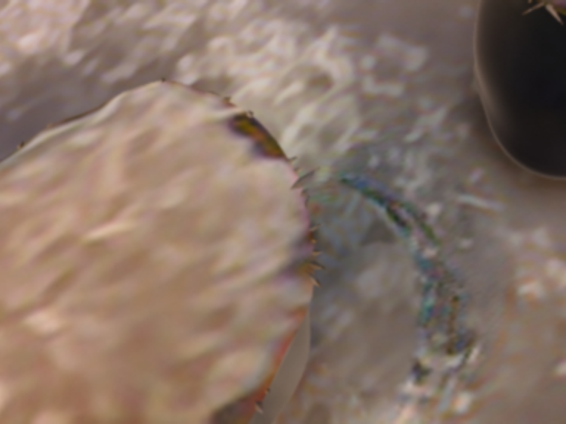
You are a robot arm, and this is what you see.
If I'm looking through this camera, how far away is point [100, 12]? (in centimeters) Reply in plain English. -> About 30.8 centimeters from the camera.
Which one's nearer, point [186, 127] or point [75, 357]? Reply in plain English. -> Should be point [75, 357].
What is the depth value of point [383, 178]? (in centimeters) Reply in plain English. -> Roughly 26.5 centimeters from the viewpoint.
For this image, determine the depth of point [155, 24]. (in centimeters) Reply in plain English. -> That's 30.4 centimeters.
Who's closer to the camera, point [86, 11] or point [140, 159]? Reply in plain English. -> Point [140, 159] is in front.
